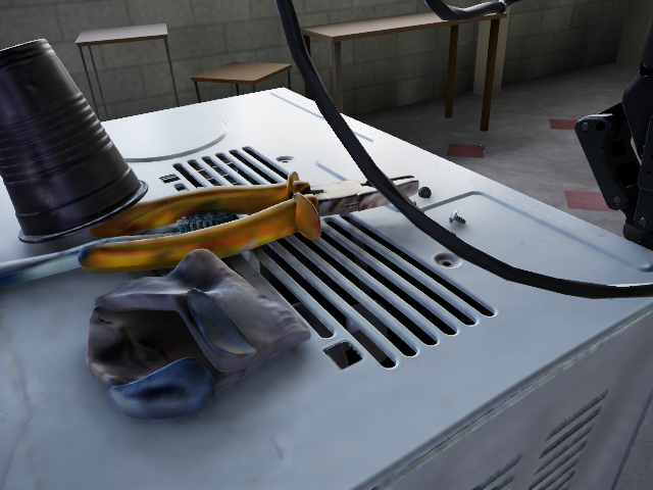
- Can you tell if the black plastic cup at <54, 151> is more than 20 inches away from the camera? (Y/N)
= N.
- Is point <347, 376> in front of point <88, 169>, as seen from the camera? (Y/N)
= Y.
- does point <117, 336> exceed 4 inches in distance from the camera
(Y/N)
= Y.
- Can you tell how far point <196, 266> is from the camera? (in inches) No need to be exact. Number only.
= 10
- Which is closer: point <107, 143>, point <335, 265>?
= point <107, 143>
- Please compute the straight-line distance between the black plastic cup at <54, 151> and point <117, 336>. (in inches) No need to be exact. Number only.
= 5
